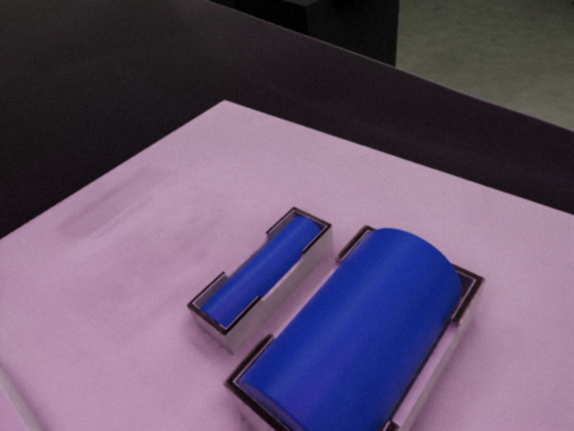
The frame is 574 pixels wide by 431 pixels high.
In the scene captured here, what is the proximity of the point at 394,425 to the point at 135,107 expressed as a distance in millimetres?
259

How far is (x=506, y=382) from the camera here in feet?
0.362

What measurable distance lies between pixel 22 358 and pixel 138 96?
0.674 ft

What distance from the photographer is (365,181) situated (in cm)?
17.8

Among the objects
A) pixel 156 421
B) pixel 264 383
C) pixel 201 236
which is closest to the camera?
pixel 264 383

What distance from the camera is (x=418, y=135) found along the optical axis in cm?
21.2

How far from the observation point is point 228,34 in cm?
35.9

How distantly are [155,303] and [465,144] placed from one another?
6.44 inches

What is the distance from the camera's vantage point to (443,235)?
0.150 metres

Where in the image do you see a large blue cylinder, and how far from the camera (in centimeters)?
(371, 329), 9.3 centimeters

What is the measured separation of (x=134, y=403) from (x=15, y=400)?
0.033 metres

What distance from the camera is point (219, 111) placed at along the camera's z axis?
0.795 feet

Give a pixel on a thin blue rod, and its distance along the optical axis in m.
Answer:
(258,270), 0.131 m

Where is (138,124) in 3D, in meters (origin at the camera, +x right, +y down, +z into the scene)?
(-0.096, -0.059, 0.260)

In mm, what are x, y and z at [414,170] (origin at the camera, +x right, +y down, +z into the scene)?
(57, -20, 180)

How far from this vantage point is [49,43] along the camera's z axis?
1.336 ft

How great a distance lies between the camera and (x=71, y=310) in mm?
148

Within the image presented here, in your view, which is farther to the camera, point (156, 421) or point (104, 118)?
point (104, 118)

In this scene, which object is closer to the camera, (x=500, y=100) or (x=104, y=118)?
(x=104, y=118)
